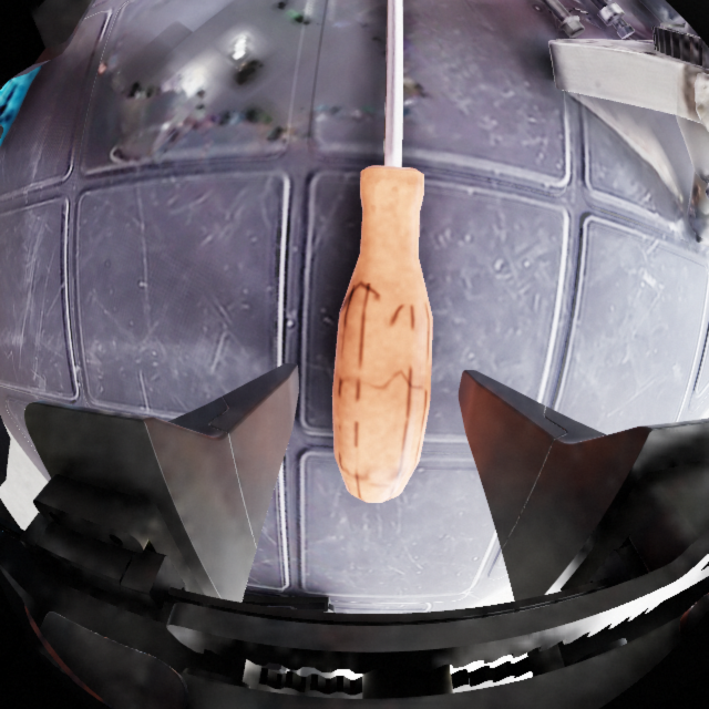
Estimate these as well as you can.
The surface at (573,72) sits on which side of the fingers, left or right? Right.
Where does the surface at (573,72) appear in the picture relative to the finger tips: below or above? Above.
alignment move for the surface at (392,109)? 0.003 m right, then 0.087 m up.
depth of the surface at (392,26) ~0.081 m.
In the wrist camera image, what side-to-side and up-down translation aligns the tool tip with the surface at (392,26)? 0.004 m right, then 0.122 m up.
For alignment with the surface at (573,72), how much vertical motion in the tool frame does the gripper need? 0.111 m up.
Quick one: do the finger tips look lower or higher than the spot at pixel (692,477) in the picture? Higher.
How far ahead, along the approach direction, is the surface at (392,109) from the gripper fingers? ~0.013 m.
